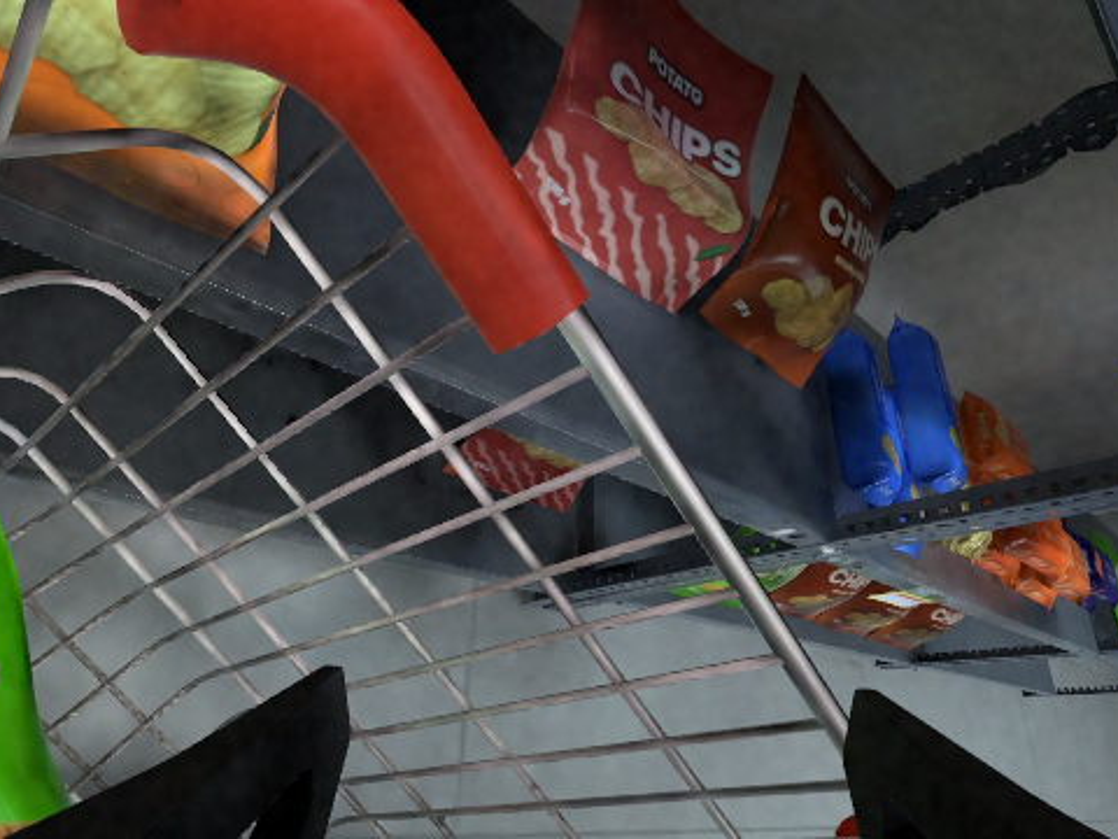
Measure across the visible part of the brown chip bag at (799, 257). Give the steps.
True size ≈ 23.4 cm
Endpoints: (757, 356), (852, 137)
Size in the image = √((852 - 757)² + (356 - 137)²) = 239 px
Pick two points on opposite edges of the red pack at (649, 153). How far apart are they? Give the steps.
True size ≈ 22.2 cm
Endpoints: (602, 270), (701, 25)
Size in the image = √((701 - 602)² + (270 - 25)²) = 264 px
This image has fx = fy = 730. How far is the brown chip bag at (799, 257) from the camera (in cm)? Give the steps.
Depth = focal length · true size / size in the image = 730 · 23.4 / 239 = 71.5 cm
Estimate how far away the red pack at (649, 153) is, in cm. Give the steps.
Depth = focal length · true size / size in the image = 730 · 22.2 / 264 = 61.4 cm
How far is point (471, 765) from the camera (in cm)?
25.9
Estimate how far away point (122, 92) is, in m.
0.294
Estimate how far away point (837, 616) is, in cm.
146.0
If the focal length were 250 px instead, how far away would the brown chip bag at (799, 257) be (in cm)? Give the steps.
Depth = focal length · true size / size in the image = 250 · 23.4 / 239 = 24.5 cm
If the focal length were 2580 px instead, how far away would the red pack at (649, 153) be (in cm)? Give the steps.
Depth = focal length · true size / size in the image = 2580 · 22.2 / 264 = 217.0 cm
